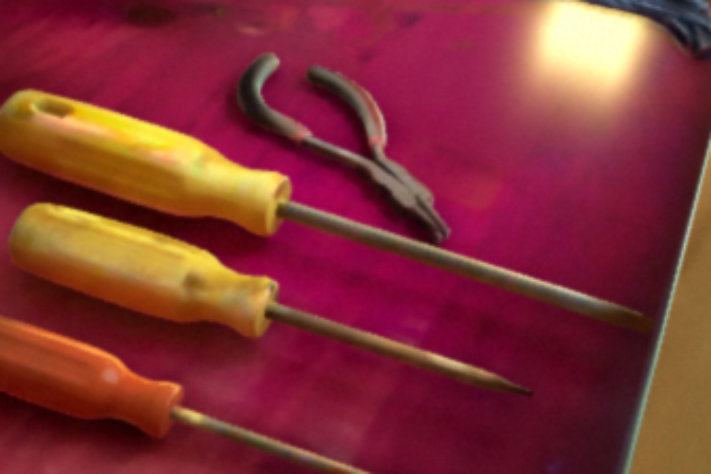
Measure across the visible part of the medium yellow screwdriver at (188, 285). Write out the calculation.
Actual size ≈ 18.0 cm
Opposite edges: (13, 227), (510, 393)
Size in the image = √((510 − 13)² + (393 − 227)²) = 524 px
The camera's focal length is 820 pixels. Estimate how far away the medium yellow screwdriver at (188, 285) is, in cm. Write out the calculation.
Depth = focal length × actual size / size in the image = 820 × 18.0 / 524 = 28.2 cm
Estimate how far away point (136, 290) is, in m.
0.28
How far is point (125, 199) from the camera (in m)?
0.33
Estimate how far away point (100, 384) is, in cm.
25.2
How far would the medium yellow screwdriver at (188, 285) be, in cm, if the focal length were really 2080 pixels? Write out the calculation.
Depth = focal length × actual size / size in the image = 2080 × 18.0 / 524 = 71.5 cm
